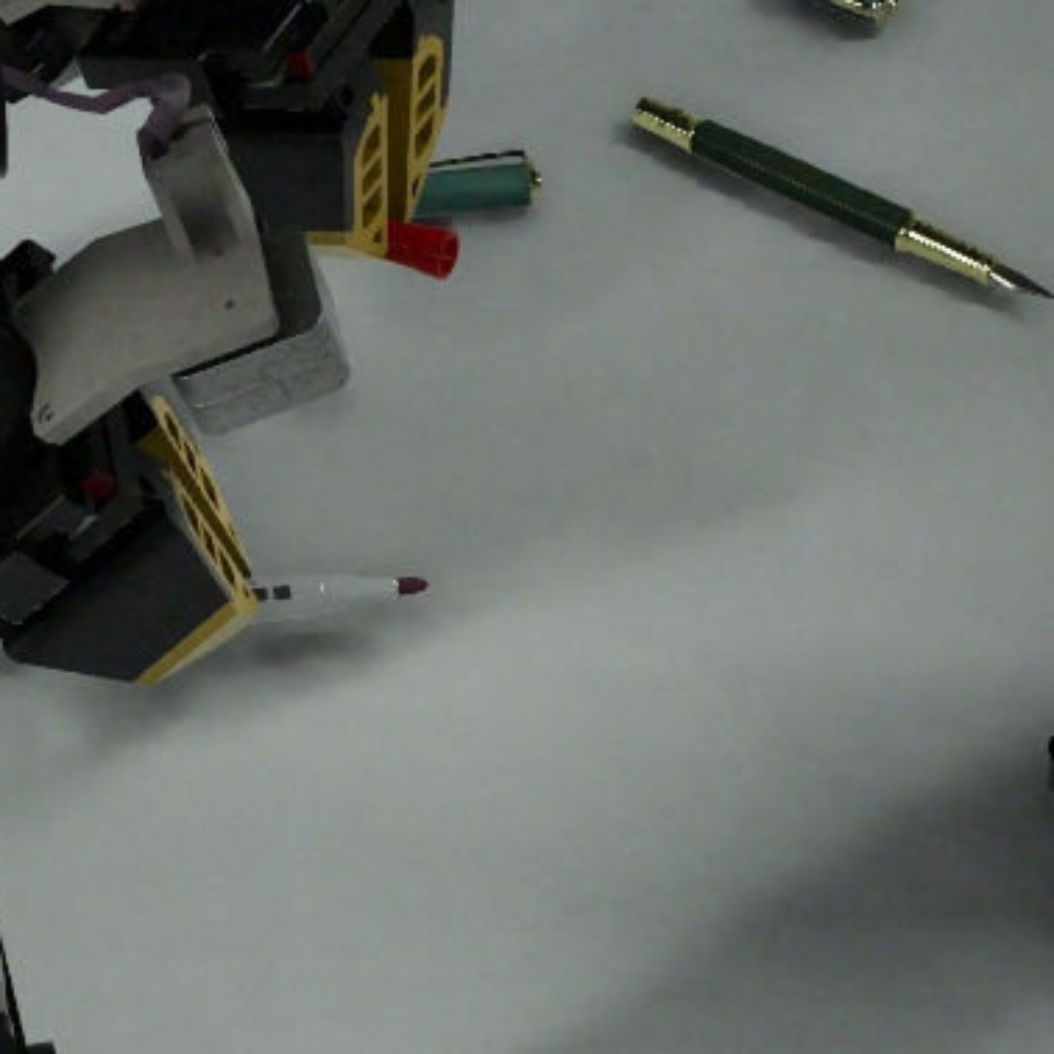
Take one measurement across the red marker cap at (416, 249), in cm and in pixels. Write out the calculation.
Real size ≈ 2.0 cm
Endpoints: (388, 244), (456, 256)
Size in the image = √((456 − 388)² + (256 − 244)²) = 69 px
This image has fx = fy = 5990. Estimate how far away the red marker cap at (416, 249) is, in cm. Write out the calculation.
Depth = focal length × real size / size in the image = 5990 × 2.0 / 69 = 173.6 cm
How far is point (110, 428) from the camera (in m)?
1.508
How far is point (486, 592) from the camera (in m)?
1.604
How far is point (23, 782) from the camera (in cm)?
156.1
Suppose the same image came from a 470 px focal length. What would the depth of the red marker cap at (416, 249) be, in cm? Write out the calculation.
Depth = focal length × real size / size in the image = 470 × 2.0 / 69 = 13.6 cm
